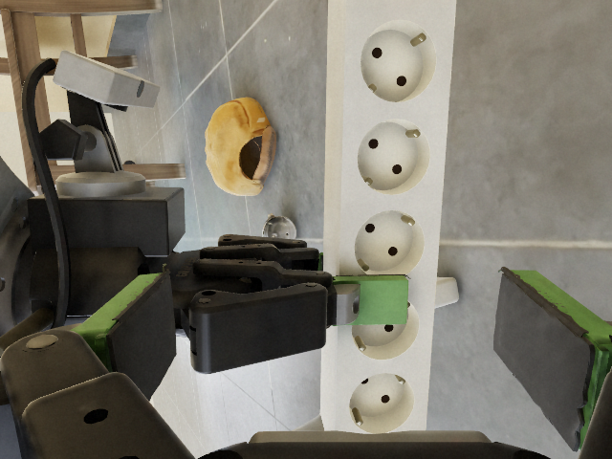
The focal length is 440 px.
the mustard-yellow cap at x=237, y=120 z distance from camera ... 815 mm
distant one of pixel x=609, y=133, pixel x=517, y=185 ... pixel x=517, y=185
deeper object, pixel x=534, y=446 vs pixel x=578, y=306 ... pixel x=534, y=446
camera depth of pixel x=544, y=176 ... 371 mm
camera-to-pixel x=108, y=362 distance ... 78 mm
